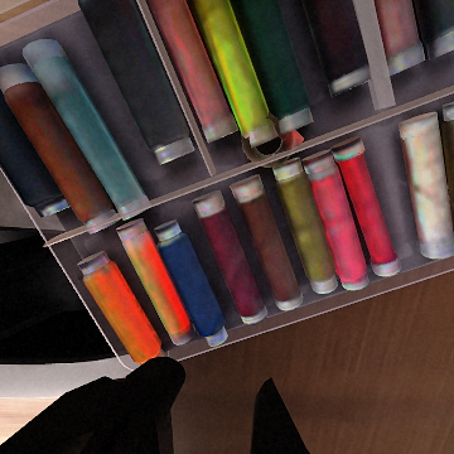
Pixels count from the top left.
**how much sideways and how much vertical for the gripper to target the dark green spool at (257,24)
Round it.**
1 cm to the right, then 11 cm up

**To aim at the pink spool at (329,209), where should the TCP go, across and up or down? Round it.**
4 cm to the right, then 5 cm up

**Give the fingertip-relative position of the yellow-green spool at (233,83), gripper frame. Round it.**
0 cm to the right, then 9 cm up, then 5 cm forward

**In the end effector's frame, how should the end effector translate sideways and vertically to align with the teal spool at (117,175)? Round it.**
4 cm to the left, then 6 cm up

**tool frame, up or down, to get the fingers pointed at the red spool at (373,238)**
up

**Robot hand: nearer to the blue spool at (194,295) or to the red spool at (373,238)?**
the blue spool

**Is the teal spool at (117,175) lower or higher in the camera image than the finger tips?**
higher

